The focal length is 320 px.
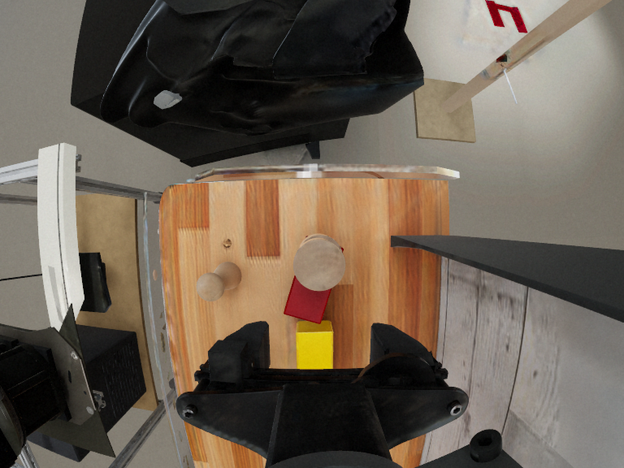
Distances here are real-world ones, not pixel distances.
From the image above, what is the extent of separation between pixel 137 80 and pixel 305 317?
296 mm

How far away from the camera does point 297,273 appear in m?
0.170

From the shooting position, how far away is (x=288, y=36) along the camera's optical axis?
0.773ft

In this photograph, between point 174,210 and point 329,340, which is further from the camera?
point 174,210

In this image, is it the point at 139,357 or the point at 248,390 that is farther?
the point at 139,357

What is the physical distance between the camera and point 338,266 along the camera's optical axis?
0.170 metres

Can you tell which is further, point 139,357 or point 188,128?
point 139,357

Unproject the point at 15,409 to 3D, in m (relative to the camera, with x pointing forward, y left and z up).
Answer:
(0.156, 0.257, -0.152)

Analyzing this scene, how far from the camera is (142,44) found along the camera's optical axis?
0.261 m

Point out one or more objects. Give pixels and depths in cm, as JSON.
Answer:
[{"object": "wooden cylinder", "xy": [321, 257], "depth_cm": 17.0}]

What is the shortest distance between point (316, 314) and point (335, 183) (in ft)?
0.351

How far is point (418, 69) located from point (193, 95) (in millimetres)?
314

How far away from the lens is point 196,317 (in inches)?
10.28

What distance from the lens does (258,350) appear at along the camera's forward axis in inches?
4.70

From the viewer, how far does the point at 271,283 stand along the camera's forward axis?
0.261m

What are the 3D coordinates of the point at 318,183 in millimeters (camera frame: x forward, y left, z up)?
(259, -5, 42)

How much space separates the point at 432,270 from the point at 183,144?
535 mm

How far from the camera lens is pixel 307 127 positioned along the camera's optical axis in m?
0.657
